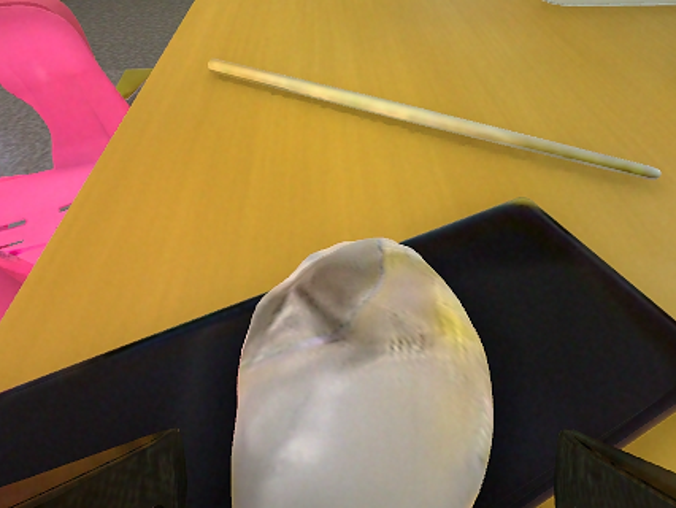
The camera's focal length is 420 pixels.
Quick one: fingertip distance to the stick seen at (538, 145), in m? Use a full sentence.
The Euclidean distance from the gripper fingertips to the stick seen at (538, 145) is 0.147m.
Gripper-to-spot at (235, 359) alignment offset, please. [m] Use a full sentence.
Before approaching the spot at (235, 359), the arm must first move 0.032m left and 0.006m up.
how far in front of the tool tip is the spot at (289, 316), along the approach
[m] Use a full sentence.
Looking down the gripper's axis, the fingertips are behind the spot at (289, 316) by 0.023m.
